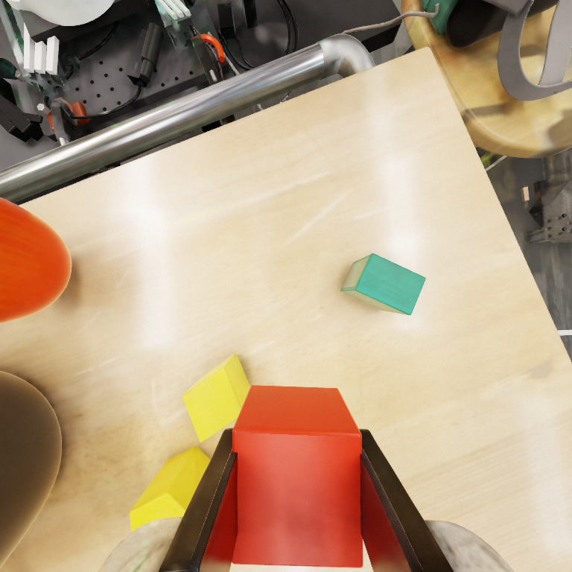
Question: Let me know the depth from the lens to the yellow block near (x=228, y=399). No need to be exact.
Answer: 0.13 m

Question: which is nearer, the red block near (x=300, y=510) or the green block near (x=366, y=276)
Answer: the red block

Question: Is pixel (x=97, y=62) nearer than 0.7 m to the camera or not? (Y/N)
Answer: Y

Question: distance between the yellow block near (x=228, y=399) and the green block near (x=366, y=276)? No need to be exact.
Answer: 0.12 m

